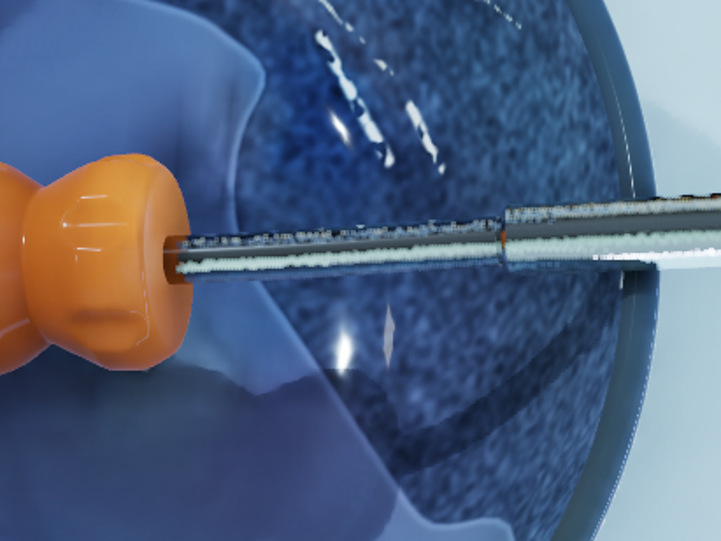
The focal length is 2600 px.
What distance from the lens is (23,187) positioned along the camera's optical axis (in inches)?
13.78

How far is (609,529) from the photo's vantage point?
1.311ft

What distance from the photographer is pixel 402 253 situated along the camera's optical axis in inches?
13.40

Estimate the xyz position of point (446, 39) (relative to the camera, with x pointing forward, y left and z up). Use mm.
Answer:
(381, -13, 34)

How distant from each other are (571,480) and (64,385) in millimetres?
90

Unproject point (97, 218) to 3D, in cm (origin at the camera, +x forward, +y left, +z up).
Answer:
(34.0, 3.5, 0.7)

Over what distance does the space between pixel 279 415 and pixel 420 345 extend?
0.93 inches

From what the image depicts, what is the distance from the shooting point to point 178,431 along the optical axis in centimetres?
38.7

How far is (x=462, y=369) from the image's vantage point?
376mm

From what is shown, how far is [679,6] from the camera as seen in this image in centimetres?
43.3

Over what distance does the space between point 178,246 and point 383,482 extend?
5.3cm

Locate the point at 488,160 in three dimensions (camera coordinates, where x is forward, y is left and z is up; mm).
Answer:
(378, -18, 16)

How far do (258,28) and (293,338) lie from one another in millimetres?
49

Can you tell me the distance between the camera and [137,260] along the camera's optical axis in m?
0.338

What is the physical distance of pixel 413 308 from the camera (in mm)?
386

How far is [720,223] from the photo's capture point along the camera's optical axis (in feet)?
1.084
